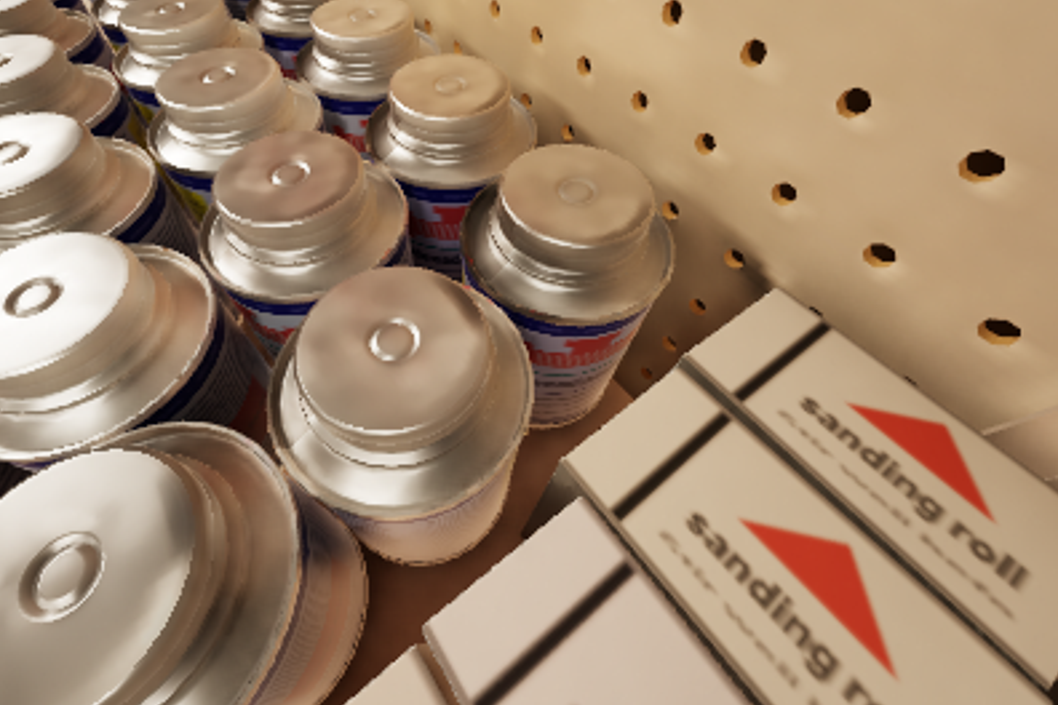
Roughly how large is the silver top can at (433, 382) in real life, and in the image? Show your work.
Physical size ~ 6.5 cm
Edge pixels: (323, 503), (500, 309)
Size in the image = sqrt((500 - 323)**2 + (503 - 309)**2) = 263 px
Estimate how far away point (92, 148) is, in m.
0.148
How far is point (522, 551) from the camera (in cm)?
8.7
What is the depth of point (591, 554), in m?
0.086
